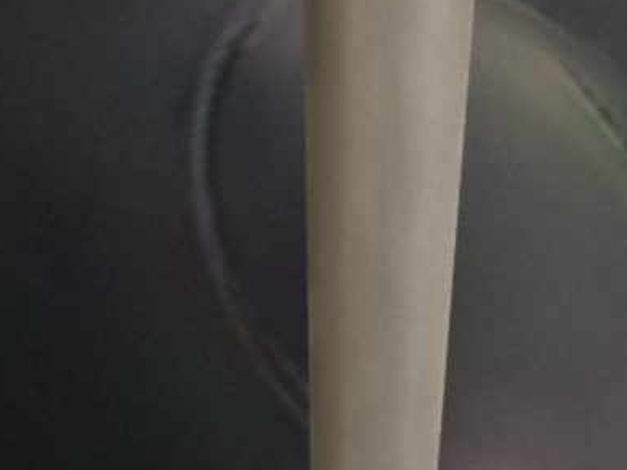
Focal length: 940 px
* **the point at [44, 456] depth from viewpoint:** 16.2 centimetres.
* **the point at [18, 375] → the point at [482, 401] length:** 9.9 centimetres.
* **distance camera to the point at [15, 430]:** 16.0 centimetres.
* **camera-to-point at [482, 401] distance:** 20.5 centimetres.
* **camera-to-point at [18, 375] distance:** 15.7 centimetres.
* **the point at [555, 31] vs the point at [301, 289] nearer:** The point at [301, 289].
